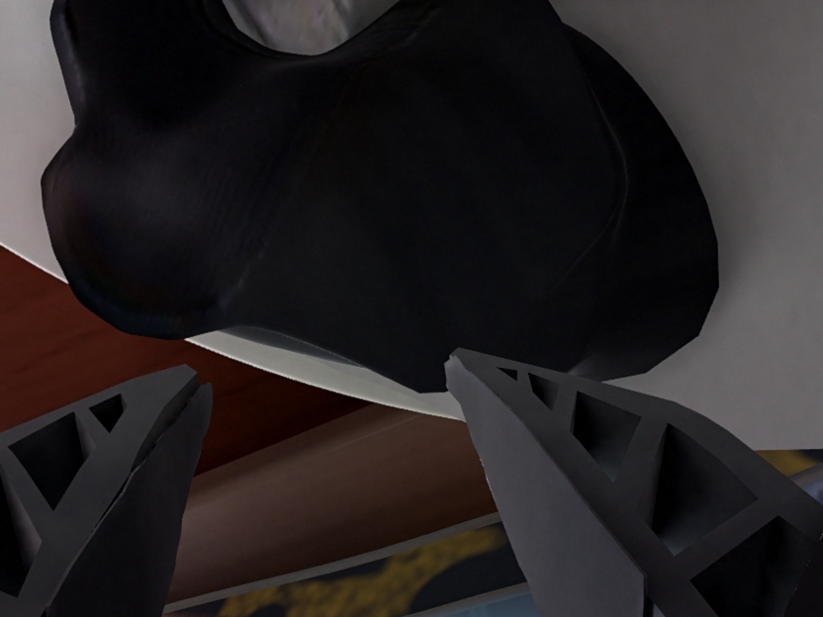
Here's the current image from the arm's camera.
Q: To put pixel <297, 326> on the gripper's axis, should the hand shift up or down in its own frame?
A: down
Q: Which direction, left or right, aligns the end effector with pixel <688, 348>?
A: right
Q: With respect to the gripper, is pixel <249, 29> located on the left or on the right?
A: left
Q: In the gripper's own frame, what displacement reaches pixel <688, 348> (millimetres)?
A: 117 to the right, then 46 down, then 104 forward
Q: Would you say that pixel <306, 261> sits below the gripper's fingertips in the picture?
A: no
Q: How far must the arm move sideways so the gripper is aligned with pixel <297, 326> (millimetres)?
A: 6 to the left
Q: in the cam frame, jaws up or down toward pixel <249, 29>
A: up
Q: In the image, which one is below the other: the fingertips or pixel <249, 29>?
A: the fingertips
